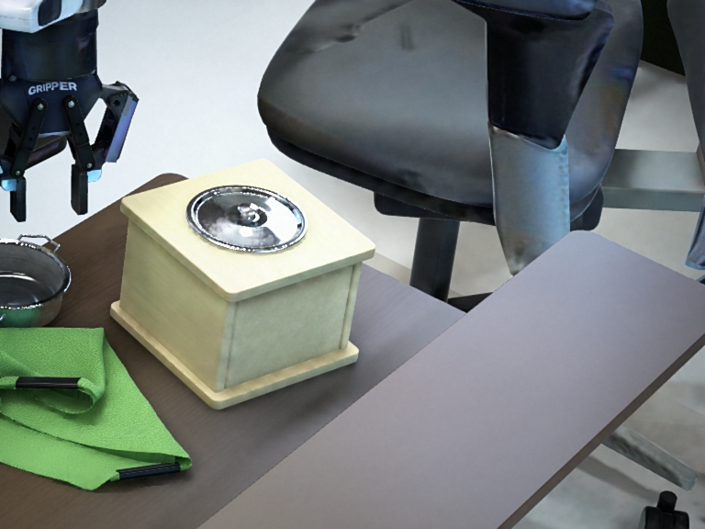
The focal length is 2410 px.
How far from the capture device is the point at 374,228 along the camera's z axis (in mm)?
3511

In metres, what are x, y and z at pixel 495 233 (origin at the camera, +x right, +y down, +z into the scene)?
(0.209, -0.045, 3.543)

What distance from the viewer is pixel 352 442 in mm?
1666

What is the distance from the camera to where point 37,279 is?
2.00 metres

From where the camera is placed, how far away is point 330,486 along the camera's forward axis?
162.2 cm

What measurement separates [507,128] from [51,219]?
1.11 metres

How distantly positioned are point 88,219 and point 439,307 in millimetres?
313

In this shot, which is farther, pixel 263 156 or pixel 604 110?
pixel 263 156

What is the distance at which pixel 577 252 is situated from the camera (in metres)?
1.92

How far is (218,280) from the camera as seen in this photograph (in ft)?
6.04

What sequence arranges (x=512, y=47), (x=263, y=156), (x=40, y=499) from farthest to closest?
1. (x=263, y=156)
2. (x=512, y=47)
3. (x=40, y=499)

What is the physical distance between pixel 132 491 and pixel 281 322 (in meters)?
0.20

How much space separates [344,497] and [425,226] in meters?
1.31

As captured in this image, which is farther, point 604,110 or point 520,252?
point 604,110

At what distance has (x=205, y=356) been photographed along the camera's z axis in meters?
1.89

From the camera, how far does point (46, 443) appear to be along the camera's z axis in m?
1.82

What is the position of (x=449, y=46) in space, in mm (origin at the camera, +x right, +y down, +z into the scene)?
(113, -255, 2828)
